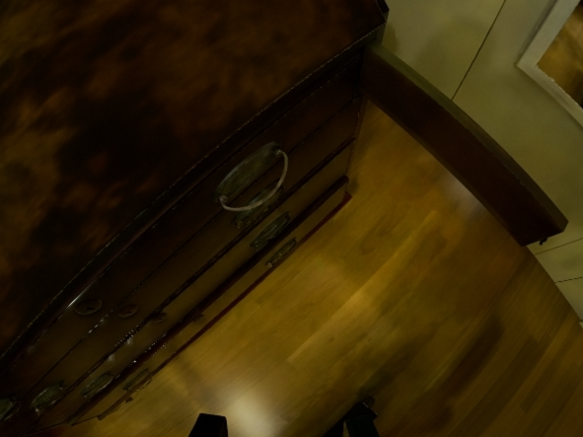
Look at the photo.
**I'd like to know which is nearer the camera: the wide drawer located at 282,214 or point 549,250.**
the wide drawer located at 282,214

**the depth at point 537,55?**
53.7 centimeters

**quick q: point 434,78 under 200 centimeters from the cam? (yes/no)**
yes

**Check whether the distance from the camera to point 407,248 exceeds 50 centimeters. (yes/no)**
yes

**Say the depth of point 395,215.**
112.6 centimeters

**What depth would a depth sensor at the camera report for point 126,434?**
94.1 centimeters

**i need the depth for point 191,296**
63.2 centimeters

**Work out how far point 549,250 is from the wide drawer located at 282,214.**
95.8 centimeters

